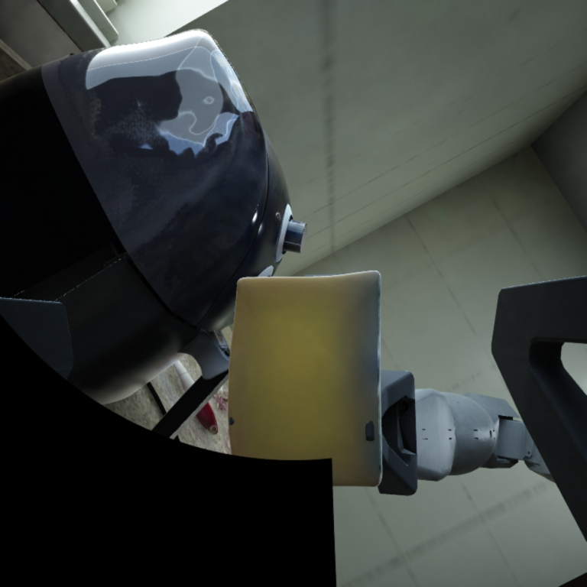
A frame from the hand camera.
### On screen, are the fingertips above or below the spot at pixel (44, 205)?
Below

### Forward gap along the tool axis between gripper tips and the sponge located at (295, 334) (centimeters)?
Roughly 10.2 cm

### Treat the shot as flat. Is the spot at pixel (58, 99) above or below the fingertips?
Above

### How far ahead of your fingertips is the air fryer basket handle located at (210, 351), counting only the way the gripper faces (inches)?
Roughly 12.1 in

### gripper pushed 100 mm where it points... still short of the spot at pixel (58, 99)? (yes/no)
Yes

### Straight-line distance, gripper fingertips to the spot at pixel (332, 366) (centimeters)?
Roughly 11.1 cm

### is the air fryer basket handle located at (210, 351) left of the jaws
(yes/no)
Yes

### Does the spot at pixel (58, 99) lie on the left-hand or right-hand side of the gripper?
Left

